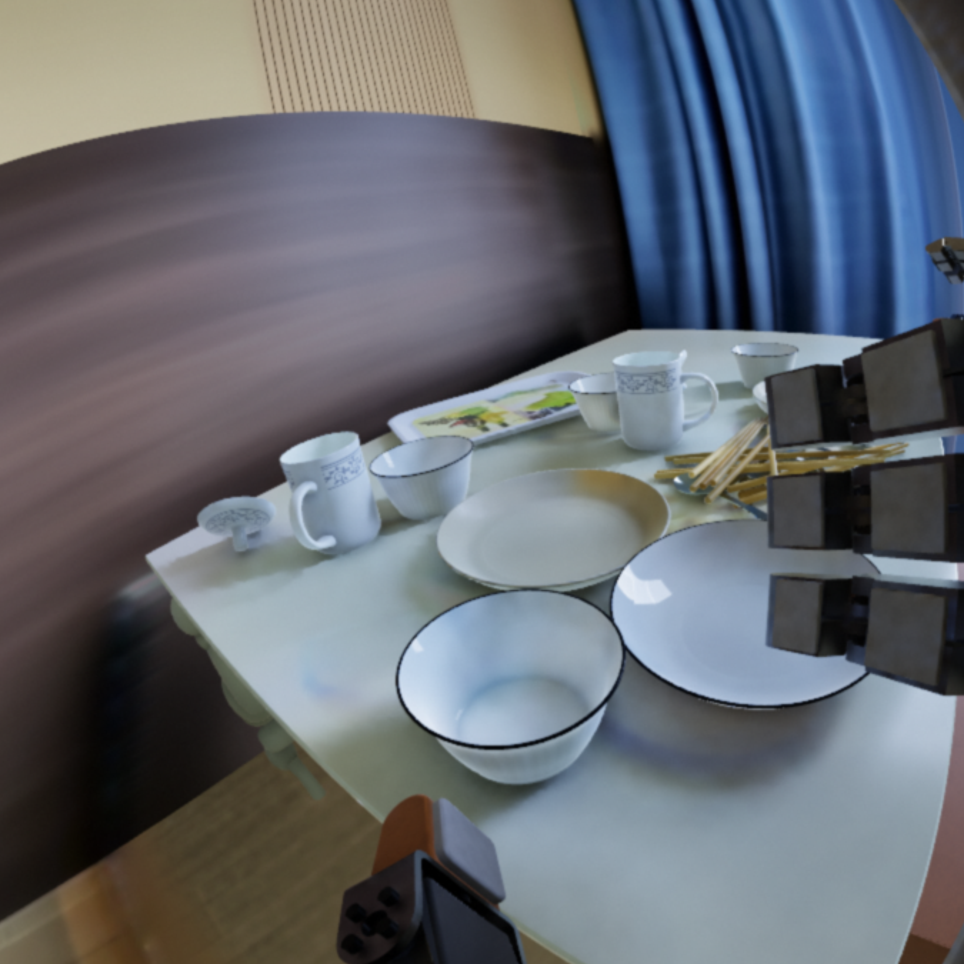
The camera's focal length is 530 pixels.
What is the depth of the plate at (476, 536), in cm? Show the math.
Physical size ≈ 19.2 cm
Edge pixels: (438, 529), (666, 529)
Size in pixels = 666 - 438 = 228 px
Distance = focal length · physical size / size in pixels = 530 · 19.2 / 228 = 44.6 cm
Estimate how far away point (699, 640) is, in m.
0.294
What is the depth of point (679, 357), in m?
0.545
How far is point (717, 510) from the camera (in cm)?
43.3
